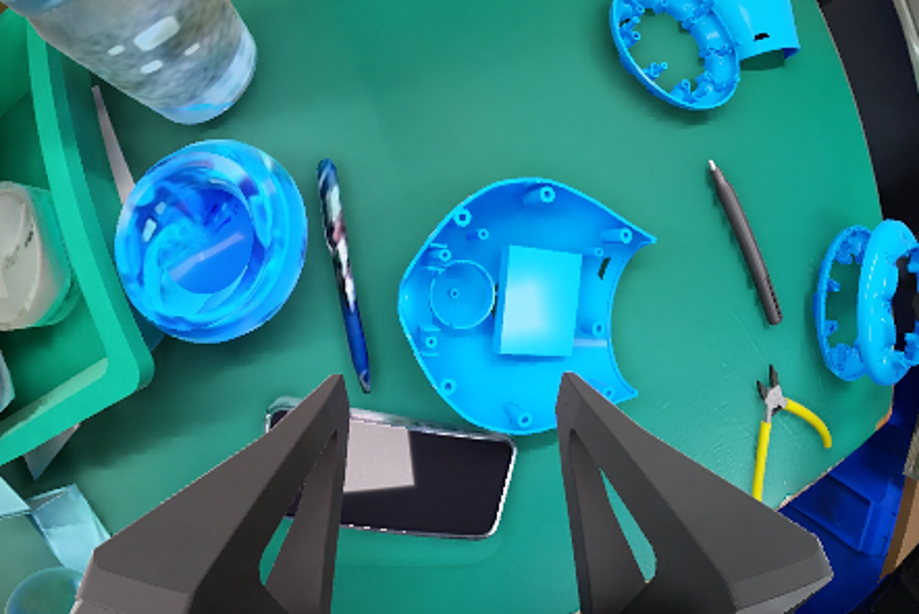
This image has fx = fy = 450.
> Along the approach vector, what's the offset from the TCP to the blue patterned pen located at column 331, row 223, in centimeters? Number only.
15
> Sideways move to line up with the large blue plastic housing located at column 537, row 344, please. Give it in centimeters. Number only. Use signs: + is right.
5
> Does reaching the blue patterned pen located at column 331, row 223 mean moving the hand left or right?
left
> nearest to the jaws — the translucent bottle located at column 144, row 50 or the blue plastic ring located at column 876, row 288?
translucent bottle
> How far across, left or right, is the spot at column 148, row 184 from the jaws, in centimeters? Number only. Count right as positive.
-15
> How big is the sideways gap from the hand to the spot at column 793, row 34, and which way, in centimeters? Number only. Use signs: + is right.
29
> Distance of the spot at column 483, row 371 from the gripper fingertips, in centimeters? Number only.
15
